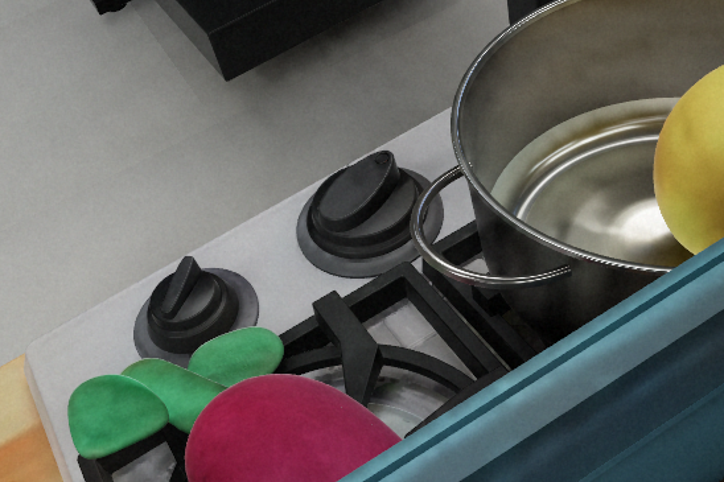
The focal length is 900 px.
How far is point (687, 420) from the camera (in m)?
0.134
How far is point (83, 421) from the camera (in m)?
0.254
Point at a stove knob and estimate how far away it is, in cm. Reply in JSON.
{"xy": [358, 229], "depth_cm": 34.2}
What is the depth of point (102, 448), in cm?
24.6
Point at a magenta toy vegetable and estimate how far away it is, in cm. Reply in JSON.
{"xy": [231, 443], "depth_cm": 23.6}
